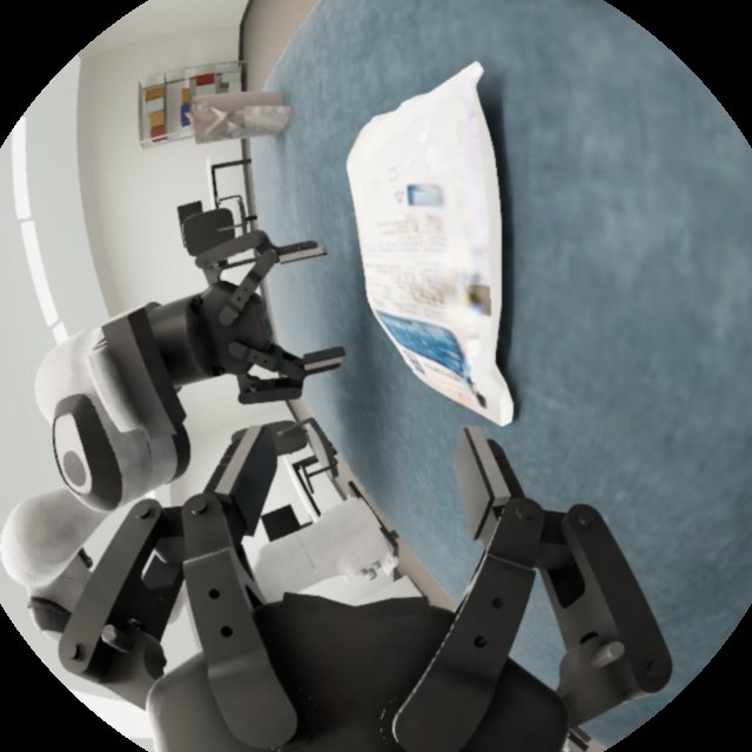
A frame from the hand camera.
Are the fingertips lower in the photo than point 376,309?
yes
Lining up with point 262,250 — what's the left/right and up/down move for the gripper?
left: 83 mm; up: 66 mm
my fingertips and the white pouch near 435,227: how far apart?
98 mm
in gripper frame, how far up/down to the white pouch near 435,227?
up: 79 mm
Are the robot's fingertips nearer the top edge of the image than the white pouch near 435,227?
no
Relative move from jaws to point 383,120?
right: 9 mm; up: 150 mm; forward: 102 mm
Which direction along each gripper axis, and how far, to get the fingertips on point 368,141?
right: 0 mm; up: 133 mm; forward: 95 mm
